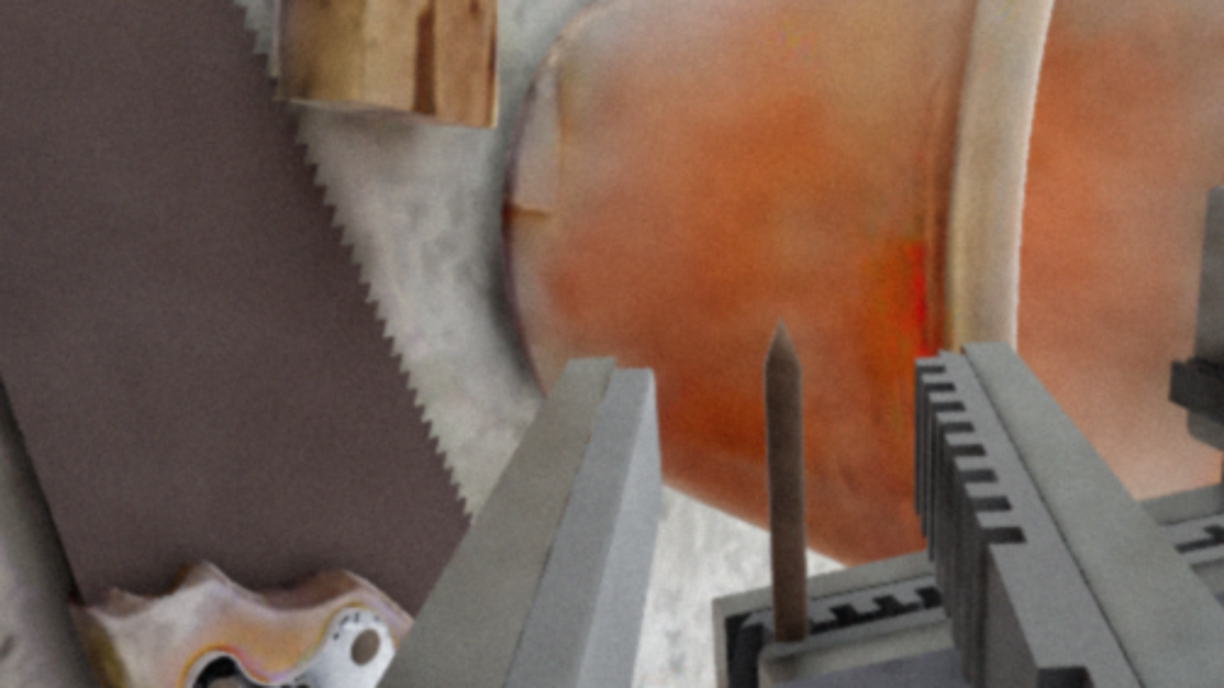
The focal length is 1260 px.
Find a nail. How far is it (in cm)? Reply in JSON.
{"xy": [783, 408], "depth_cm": 9.5}
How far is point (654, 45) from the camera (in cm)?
37.5
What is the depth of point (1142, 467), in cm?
49.4
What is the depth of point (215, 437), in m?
0.339
